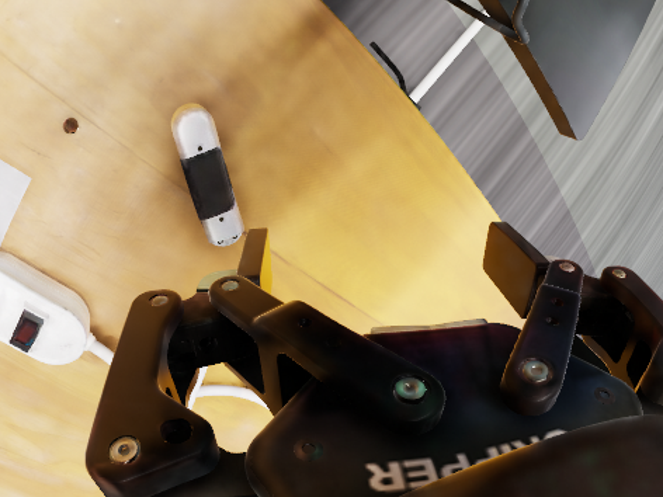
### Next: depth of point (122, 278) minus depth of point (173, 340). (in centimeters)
Approx. 15.0 cm.

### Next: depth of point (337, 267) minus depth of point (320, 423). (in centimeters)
Approx. 24.2 cm.

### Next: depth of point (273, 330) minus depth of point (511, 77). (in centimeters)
Approx. -111.1 cm.

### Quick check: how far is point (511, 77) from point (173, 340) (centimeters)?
Approx. 139.8 cm.

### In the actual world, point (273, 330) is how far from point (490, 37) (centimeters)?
Approx. 131.8 cm.

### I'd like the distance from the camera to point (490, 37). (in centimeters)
Approx. 109.7 cm.

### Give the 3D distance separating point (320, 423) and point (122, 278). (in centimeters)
Approx. 22.5 cm.

